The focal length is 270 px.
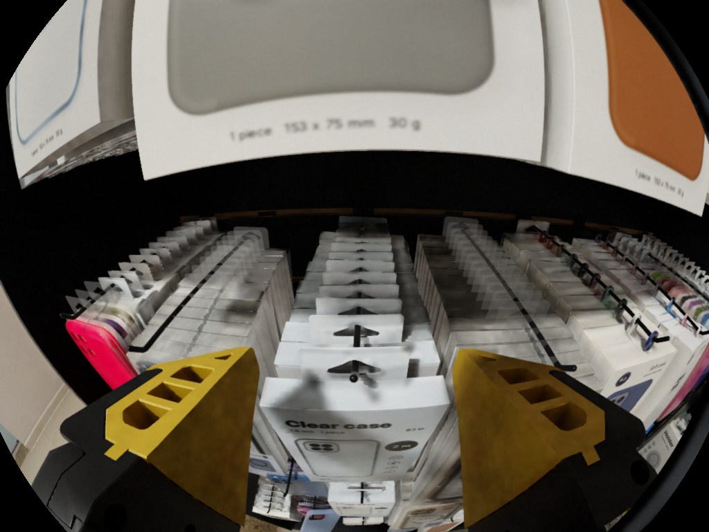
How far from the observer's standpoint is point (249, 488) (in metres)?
0.46

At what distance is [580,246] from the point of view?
10.38 inches

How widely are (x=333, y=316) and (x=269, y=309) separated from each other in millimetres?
104

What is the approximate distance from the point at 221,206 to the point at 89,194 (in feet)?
0.59

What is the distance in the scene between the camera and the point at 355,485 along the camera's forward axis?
0.28m

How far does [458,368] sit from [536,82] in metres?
0.09

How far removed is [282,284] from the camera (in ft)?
0.85

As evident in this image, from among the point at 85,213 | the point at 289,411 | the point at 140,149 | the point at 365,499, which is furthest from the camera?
the point at 365,499

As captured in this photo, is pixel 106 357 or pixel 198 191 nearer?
pixel 106 357

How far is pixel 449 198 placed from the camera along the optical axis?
0.31 meters

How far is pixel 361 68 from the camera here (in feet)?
0.15

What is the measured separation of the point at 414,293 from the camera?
195 mm

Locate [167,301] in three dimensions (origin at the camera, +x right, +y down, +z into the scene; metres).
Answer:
(-0.162, 0.031, 0.194)

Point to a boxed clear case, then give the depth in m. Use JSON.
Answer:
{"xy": [359, 437], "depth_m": 0.129}

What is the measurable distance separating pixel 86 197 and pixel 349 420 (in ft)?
1.00

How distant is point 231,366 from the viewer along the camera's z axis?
70 mm

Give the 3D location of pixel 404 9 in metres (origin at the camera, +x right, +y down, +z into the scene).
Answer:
(0.010, -0.053, 0.037)

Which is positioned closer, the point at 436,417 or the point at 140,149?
the point at 140,149
